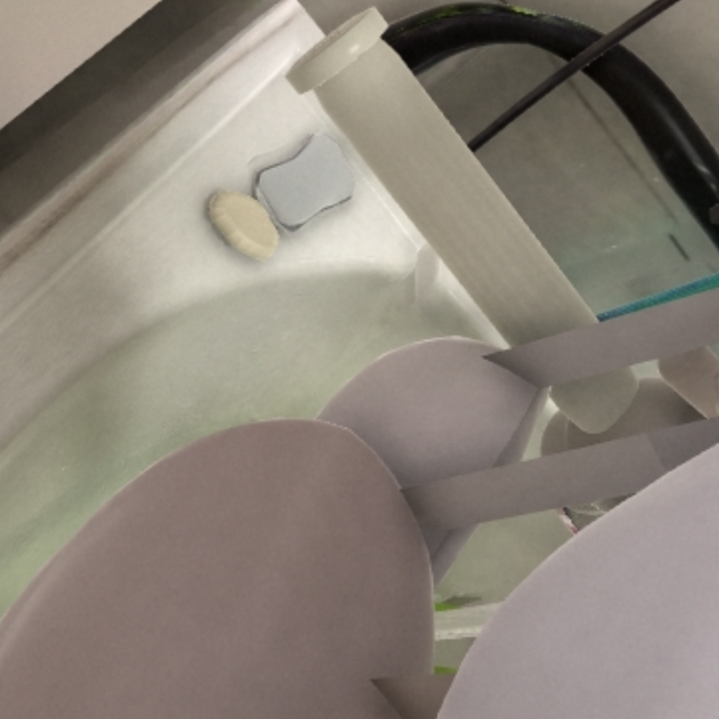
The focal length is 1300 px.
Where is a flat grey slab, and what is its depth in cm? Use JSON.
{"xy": [286, 186], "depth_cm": 66.4}
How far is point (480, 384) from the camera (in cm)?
32.6
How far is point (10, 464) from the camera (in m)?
0.567
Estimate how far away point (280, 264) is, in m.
0.654
